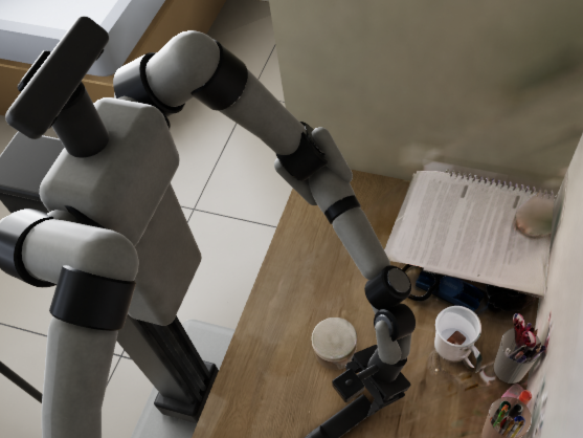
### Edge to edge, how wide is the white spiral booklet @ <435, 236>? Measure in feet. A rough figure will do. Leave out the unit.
1

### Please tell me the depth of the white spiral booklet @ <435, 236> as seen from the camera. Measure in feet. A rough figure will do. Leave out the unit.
4

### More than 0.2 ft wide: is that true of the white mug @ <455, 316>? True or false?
True.

